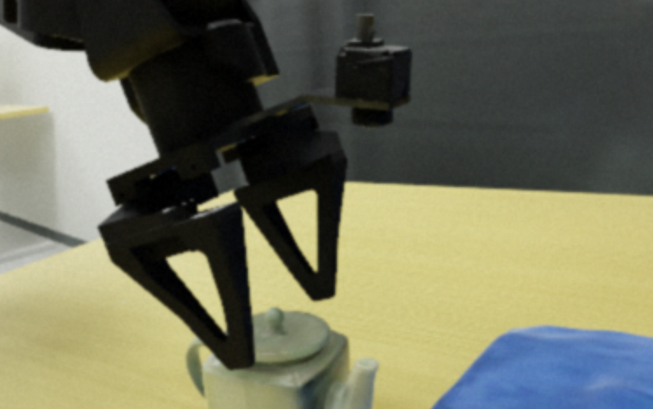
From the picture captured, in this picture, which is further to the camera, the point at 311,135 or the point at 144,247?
the point at 311,135

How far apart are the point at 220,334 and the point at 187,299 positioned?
0.022m

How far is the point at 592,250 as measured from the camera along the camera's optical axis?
687 mm

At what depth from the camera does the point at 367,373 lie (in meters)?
0.333

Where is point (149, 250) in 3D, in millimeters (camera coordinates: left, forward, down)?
(79, 312, 21)

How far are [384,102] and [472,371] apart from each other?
18.0 centimetres

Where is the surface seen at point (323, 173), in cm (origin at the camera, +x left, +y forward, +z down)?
(0.3, 37.8, -1.6)

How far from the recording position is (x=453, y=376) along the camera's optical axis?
1.535 ft

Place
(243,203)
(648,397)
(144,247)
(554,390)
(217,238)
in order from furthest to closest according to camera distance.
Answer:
1. (243,203)
2. (554,390)
3. (648,397)
4. (144,247)
5. (217,238)

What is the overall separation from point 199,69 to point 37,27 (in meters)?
0.096

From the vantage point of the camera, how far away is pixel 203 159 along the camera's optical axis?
0.961 ft

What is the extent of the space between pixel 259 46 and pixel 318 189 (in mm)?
82

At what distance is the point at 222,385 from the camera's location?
33.8 centimetres

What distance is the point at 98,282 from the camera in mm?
691

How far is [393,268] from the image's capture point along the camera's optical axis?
2.216 feet

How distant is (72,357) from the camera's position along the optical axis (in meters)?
0.525

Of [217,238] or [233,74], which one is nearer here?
[217,238]
